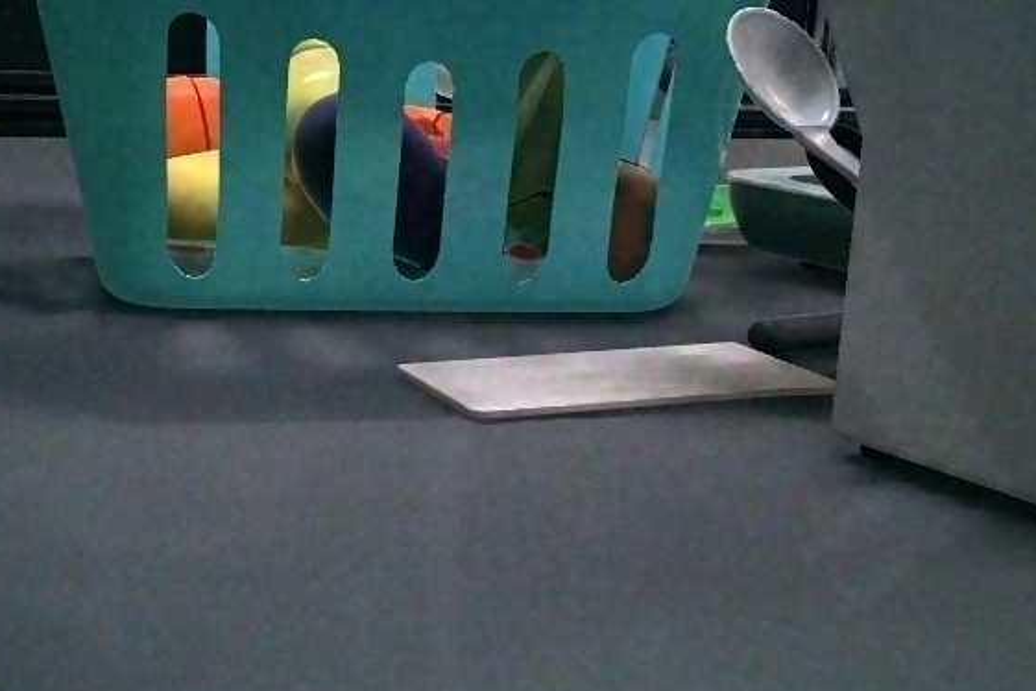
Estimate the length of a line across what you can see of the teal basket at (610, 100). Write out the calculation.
Physical size ~ 18.9 cm
Opposite edges: (72, 156), (725, 156)
Apparent size = 725 - 72 = 653 px
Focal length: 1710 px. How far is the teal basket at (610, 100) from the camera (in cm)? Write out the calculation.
Distance = focal length * physical size / apparent size = 1710 * 18.9 / 653 = 49.5 cm
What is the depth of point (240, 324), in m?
0.492
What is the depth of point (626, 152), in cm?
61.4
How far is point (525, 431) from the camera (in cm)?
39.7
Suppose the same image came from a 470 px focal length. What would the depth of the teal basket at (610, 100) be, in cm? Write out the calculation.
Distance = focal length * physical size / apparent size = 470 * 18.9 / 653 = 13.6 cm
